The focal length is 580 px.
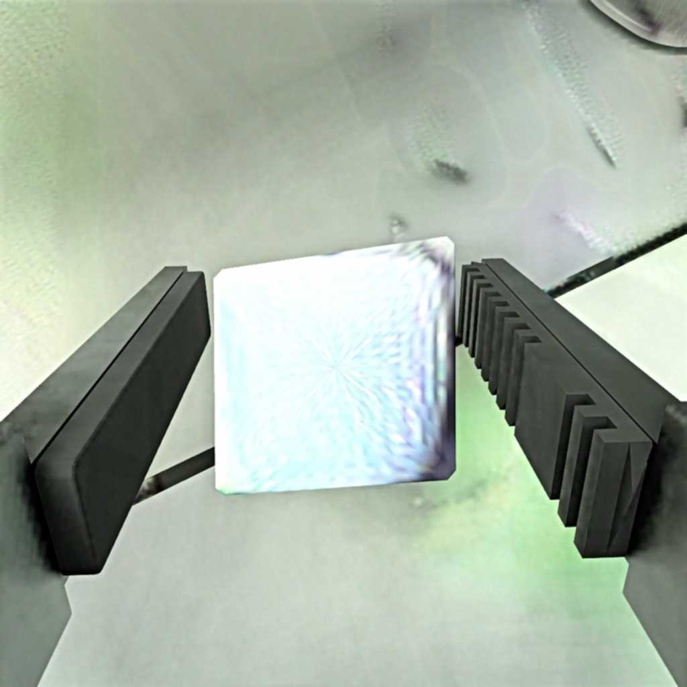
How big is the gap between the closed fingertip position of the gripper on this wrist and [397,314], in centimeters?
1.1

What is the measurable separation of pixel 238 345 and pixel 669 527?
7.0 centimetres

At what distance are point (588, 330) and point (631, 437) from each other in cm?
2.3

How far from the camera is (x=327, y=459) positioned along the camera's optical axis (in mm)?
96

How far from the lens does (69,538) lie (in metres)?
0.047

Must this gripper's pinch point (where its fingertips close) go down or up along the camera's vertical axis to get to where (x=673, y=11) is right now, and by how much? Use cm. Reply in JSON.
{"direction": "up", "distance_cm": 8.2}

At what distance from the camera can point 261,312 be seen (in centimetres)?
9.8

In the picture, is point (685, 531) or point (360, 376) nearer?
point (685, 531)

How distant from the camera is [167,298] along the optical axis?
0.267 ft

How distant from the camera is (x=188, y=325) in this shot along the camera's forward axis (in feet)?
0.273

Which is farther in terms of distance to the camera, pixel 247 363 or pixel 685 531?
pixel 247 363

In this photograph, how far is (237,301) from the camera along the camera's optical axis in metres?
0.099

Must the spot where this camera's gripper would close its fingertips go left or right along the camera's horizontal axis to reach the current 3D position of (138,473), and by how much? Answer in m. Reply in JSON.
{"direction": "left", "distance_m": 0.020}

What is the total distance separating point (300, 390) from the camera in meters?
0.097

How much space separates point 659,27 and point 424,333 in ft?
0.421

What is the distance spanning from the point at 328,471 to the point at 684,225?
0.125 meters

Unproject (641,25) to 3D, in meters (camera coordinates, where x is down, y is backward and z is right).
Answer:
(-0.088, -0.161, 0.083)

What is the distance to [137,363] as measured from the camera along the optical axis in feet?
0.203

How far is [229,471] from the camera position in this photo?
0.315ft

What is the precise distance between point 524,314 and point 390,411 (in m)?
0.032

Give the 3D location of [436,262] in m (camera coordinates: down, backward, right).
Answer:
(-0.014, -0.100, 0.016)

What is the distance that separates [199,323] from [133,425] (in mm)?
33

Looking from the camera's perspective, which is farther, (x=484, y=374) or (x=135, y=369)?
(x=484, y=374)

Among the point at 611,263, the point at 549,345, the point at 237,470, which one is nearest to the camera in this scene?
the point at 549,345

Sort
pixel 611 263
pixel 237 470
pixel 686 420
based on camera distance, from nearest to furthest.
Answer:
pixel 686 420 → pixel 237 470 → pixel 611 263

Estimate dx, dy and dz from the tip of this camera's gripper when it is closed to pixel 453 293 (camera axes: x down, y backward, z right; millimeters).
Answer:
(-1, -2, 20)

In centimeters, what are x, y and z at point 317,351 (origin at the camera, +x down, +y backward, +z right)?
(0.1, -9.8, -0.4)
